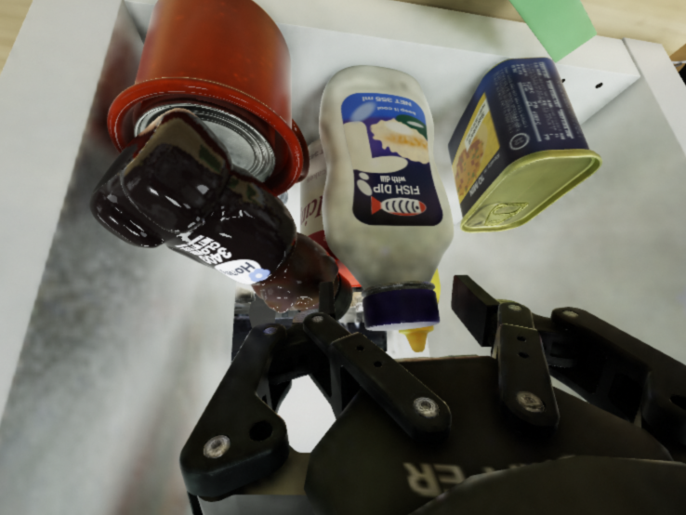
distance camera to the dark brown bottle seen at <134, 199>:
10.3 cm
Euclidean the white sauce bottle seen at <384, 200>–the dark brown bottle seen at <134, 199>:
11.4 cm
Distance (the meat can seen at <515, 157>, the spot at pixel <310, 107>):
14.6 cm
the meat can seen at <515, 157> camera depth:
17.6 cm
